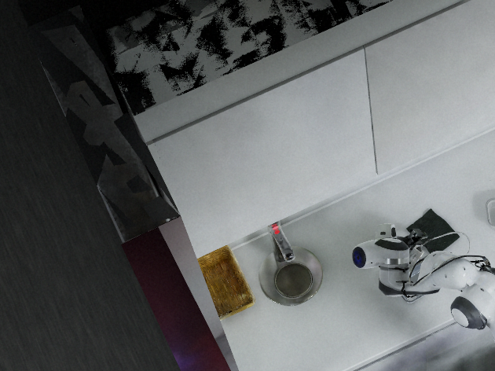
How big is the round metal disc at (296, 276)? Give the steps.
Physical size ≈ 11.9 cm
Edges: (281, 292), (305, 268)
Size in pixels = sqrt((305 - 281)^2 + (292 - 268)^2) = 34 px
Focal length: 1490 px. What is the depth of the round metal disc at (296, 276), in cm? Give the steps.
Depth = focal length * physical size / size in pixels = 1490 * 11.9 / 34 = 521.5 cm
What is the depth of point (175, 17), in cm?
380.8
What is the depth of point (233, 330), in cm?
502.4
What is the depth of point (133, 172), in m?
4.659
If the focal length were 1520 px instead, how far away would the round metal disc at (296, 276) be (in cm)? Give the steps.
Depth = focal length * physical size / size in pixels = 1520 * 11.9 / 34 = 532.0 cm
